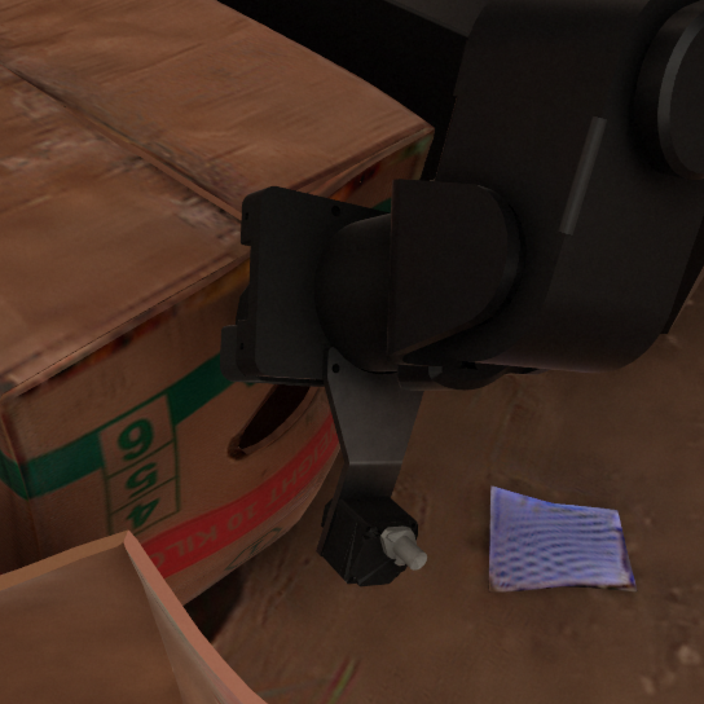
Which of the two, the spot at pixel column 117, row 404 or the spot at pixel column 269, row 93, is further from the camera?
The spot at pixel column 269, row 93.

Could you work out the distance between the spot at pixel column 650, row 18 and the spot at pixel column 139, row 436?
~27.0 centimeters.

Estimate the real-world distance between the spot at pixel column 269, row 93 and the spot at pixel column 117, row 404.
~21.3 centimeters.

Estimate the camera's range to the spot at pixel column 148, row 324.
~35.6 centimeters.

